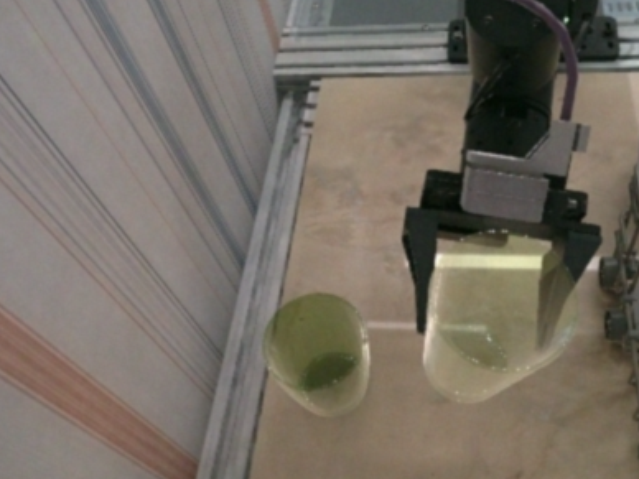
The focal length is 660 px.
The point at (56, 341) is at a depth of 418 mm.
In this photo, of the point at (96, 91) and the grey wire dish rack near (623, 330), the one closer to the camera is the point at (96, 91).
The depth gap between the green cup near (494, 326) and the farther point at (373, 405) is 101 mm.
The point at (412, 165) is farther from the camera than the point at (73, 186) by 273 mm.
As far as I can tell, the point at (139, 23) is 511 mm from the camera.
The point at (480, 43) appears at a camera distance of 367 mm.
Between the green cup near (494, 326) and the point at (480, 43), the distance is 205 mm.
